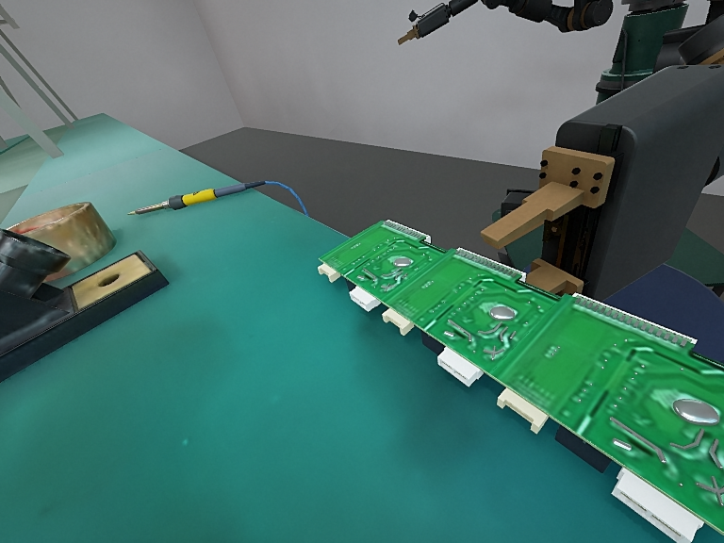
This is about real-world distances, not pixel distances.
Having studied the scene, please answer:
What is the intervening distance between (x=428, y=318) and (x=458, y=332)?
1.7cm

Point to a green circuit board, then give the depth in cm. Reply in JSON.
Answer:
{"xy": [593, 384], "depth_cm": 11.7}

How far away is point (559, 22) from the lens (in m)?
0.982

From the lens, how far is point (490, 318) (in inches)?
5.97

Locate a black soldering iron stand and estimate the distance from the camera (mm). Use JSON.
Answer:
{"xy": [23, 271], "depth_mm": 228}

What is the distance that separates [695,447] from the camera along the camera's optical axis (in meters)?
0.097

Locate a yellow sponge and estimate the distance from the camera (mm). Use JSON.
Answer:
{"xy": [130, 267], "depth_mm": 285}

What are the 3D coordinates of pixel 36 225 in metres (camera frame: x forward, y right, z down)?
(0.361, -0.383, -0.054)

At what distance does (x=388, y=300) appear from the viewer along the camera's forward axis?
0.580 feet

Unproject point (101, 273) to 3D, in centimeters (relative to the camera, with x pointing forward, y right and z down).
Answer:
(28.6, -24.3, 0.2)

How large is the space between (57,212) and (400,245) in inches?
16.78

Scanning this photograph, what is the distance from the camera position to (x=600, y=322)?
13.7 cm

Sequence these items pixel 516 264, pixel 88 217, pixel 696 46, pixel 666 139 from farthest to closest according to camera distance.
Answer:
1. pixel 516 264
2. pixel 88 217
3. pixel 696 46
4. pixel 666 139

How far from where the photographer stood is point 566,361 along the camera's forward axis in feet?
0.415

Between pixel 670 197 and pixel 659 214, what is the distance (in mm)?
11

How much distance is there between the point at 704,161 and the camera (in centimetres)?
19.0

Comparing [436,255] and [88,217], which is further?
[88,217]

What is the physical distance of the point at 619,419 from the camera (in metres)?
0.106

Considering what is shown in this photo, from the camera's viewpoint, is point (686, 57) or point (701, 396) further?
point (686, 57)
